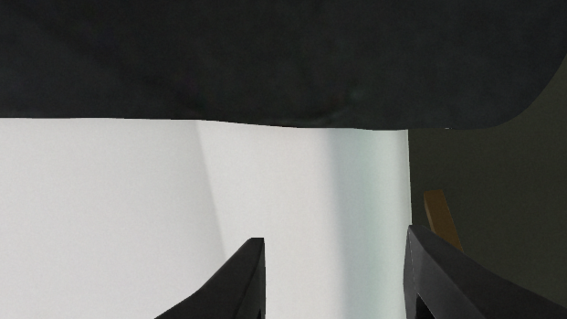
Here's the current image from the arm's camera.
The depth of pixel 3,90 exceeds that of pixel 424,278 by 0.09 m.
The photo places pixel 510,95 at a depth of 0.20 m.
Looking at pixel 512,311 and pixel 34,102, the one further back is pixel 34,102.
The distance between the lens and pixel 413,29 is 0.19 m.
Pixel 474,111 lies at roughly 0.20 m from the camera.
From pixel 34,102 to pixel 474,111 it is 0.13 m.
